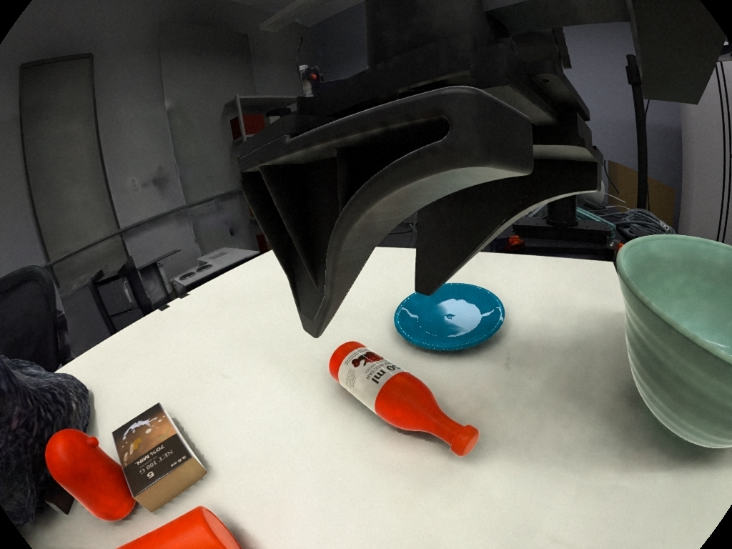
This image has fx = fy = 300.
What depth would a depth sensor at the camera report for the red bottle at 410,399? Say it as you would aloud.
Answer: One hundred forty-seven millimetres
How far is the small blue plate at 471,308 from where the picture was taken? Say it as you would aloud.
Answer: Two hundred sixty-one millimetres
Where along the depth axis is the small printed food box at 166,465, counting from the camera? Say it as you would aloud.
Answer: One hundred twenty-one millimetres
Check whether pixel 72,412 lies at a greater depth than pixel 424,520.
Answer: Yes
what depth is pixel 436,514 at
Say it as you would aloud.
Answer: One hundred six millimetres
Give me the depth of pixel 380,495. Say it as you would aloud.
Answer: One hundred twenty-two millimetres
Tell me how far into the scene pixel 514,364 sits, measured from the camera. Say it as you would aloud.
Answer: One hundred ninety-one millimetres
